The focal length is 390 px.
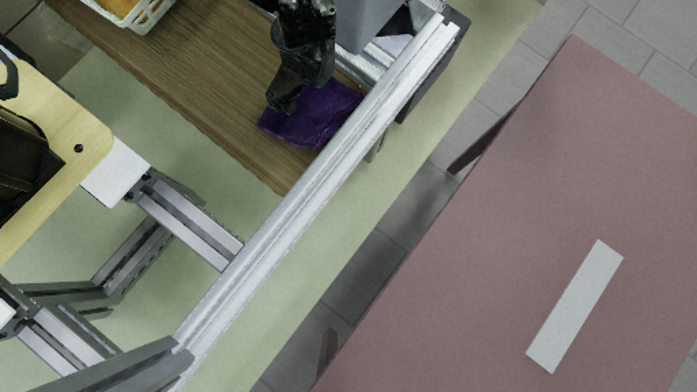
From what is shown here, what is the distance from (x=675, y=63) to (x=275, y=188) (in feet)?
5.81

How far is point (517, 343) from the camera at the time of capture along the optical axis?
0.58 m

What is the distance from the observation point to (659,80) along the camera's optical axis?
58.68 inches

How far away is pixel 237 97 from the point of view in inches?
19.51

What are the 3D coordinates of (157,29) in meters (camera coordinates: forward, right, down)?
(0.509, -0.248, -0.217)

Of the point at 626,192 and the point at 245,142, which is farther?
the point at 626,192

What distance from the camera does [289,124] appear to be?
1.567 feet

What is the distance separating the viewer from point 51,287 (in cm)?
44.7

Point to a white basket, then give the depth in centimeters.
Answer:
[138,8], 44.7 centimeters

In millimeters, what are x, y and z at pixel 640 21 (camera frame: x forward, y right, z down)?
(1536, 1145, -686)

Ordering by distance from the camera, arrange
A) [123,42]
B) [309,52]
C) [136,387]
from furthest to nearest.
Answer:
[123,42]
[309,52]
[136,387]

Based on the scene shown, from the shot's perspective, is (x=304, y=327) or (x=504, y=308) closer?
(x=504, y=308)

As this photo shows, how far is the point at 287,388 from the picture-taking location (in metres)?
1.24

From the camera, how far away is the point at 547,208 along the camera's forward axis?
2.020 ft

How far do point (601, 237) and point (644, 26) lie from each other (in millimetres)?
1402

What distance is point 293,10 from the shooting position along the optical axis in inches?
11.02

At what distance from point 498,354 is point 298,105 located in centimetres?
45.2

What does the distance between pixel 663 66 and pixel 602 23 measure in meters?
0.28
